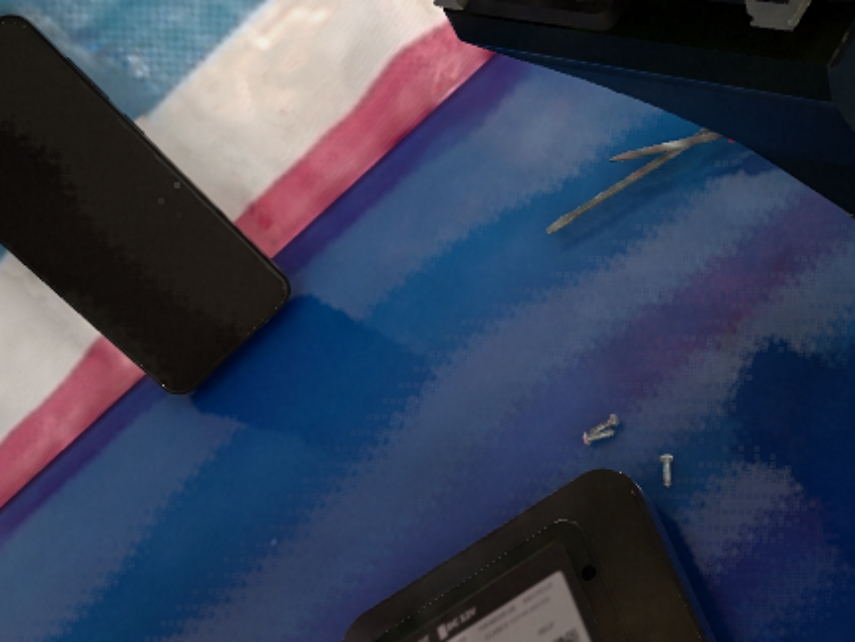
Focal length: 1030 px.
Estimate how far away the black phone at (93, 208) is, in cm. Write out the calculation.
Physical size ≈ 8.0 cm
Edge pixels: (32, 273), (155, 144)
Size in the image = √((155 − 32)² + (273 − 144)²) = 178 px
Depth = focal length × physical size / size in the image = 1030 × 8.0 / 178 = 46.3 cm
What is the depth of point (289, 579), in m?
0.389
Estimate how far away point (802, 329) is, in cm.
31.6
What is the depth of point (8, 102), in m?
0.430
